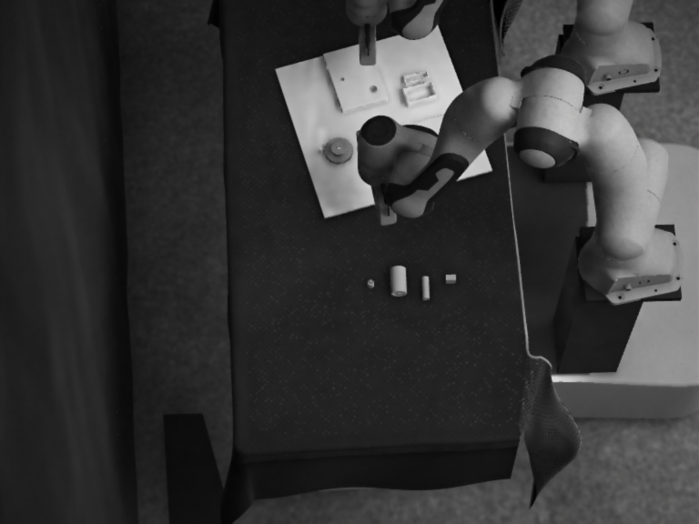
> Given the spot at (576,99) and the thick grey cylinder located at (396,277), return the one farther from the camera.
thick grey cylinder located at (396,277)
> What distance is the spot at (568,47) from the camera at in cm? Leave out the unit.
398
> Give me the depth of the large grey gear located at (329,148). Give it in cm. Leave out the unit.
394
